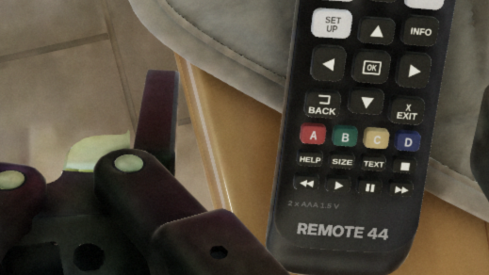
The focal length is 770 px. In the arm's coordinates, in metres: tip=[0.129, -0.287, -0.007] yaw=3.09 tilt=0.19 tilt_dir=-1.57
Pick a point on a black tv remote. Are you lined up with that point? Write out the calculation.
Black tv remote: pixel (386, 104)
Where the gripper would land: (297, 60)
Offset right in the image ≈ 0.026 m
Offset up in the image ≈ -0.011 m
Image right, in the arm's axes = (cos(yaw), sin(yaw)) = (cos(3.09), sin(3.09)) = (-0.999, 0.052)
Image up, in the arm's axes = (-sin(yaw), cos(yaw)) = (-0.052, -0.999)
Move = offset right × image right + offset up × image up = 0.026 × (-0.999, 0.052) + (-0.011) × (-0.052, -0.999) = (-0.025, 0.012) m
Target = tip + move = (0.129, -0.287) + (-0.025, 0.012) = (0.104, -0.275) m
Distance to move = √((-0.025)² + 0.012²) = 0.028 m
Lined up (within 0.02 m)? 0.028 ≥ 0.02, so no
